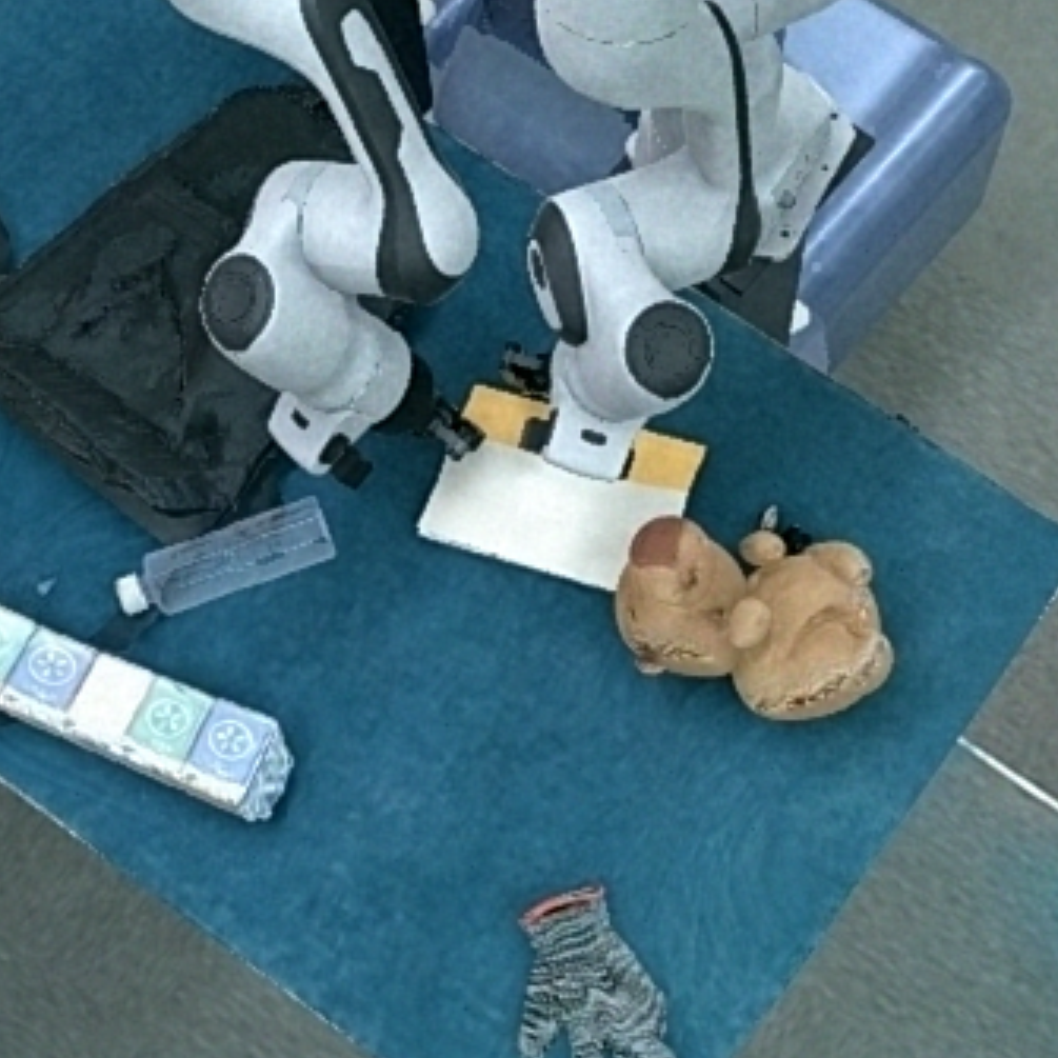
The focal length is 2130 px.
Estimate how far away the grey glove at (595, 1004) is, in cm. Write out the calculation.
Real size ≈ 11.7 cm
Opposite edges: (521, 1024), (659, 989)
Apparent size = √((659 − 521)² + (1024 − 989)²) = 142 px
Distance from the camera = focal length × real size / apparent size = 2130 × 11.7 / 142 = 175.5 cm
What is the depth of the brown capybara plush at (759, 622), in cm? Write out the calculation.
Real size ≈ 22.7 cm
Opposite edges: (615, 599), (890, 644)
Apparent size = √((890 − 615)² + (644 − 599)²) = 279 px
Distance from the camera = focal length × real size / apparent size = 2130 × 22.7 / 279 = 173.3 cm
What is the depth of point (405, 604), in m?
1.845
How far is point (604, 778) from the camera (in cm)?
180.0
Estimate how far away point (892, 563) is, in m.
1.858
